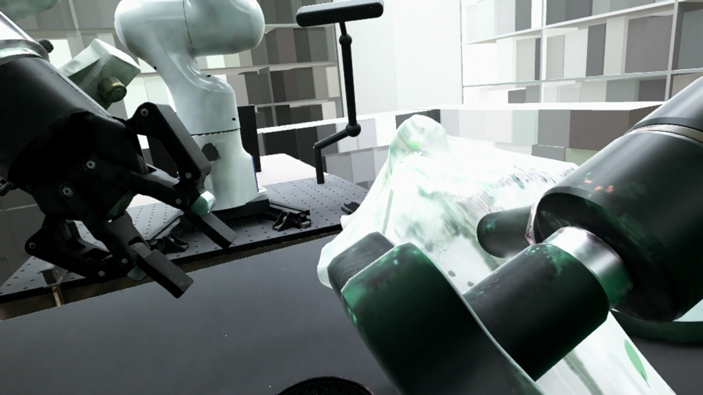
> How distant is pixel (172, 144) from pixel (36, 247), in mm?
120
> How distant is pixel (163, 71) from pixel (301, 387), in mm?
625
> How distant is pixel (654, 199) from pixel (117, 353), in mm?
498
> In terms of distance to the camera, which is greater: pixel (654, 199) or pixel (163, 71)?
pixel (163, 71)
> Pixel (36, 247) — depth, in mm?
279
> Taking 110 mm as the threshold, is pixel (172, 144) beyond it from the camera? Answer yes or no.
Yes.
